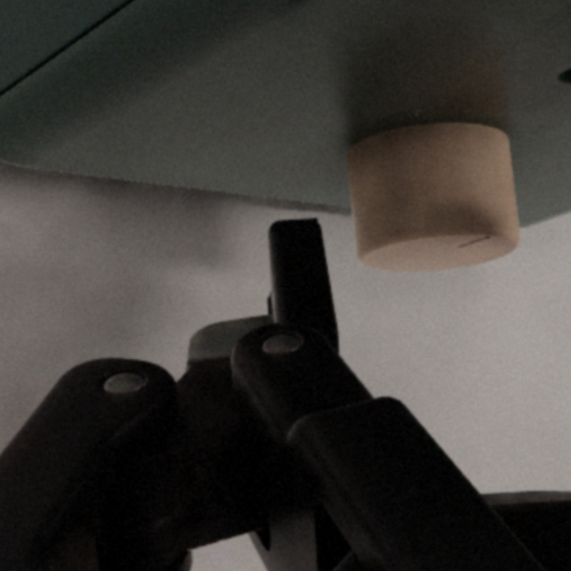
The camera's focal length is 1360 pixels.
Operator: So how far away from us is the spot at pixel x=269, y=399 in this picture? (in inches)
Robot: 6.0
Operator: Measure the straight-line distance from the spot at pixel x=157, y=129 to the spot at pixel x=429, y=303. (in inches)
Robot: 3.9
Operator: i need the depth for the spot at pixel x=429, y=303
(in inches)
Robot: 11.5
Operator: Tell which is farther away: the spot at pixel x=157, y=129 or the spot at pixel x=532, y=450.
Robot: spot at pixel x=532, y=450
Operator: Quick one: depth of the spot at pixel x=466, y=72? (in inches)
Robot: 7.8
